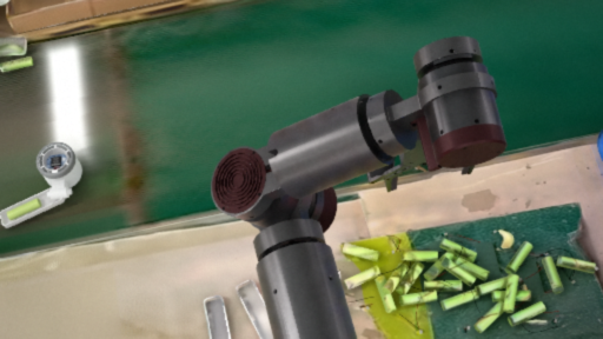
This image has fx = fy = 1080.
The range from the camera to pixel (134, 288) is 1.6 meters.
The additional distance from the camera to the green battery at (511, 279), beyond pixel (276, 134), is 0.4 meters.
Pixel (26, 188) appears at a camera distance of 1.7 meters.
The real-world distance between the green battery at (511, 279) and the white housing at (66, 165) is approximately 0.7 meters.
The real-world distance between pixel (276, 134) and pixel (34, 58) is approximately 0.8 meters.
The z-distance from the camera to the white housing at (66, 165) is 1.6 meters.
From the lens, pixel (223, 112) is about 1.7 meters away.
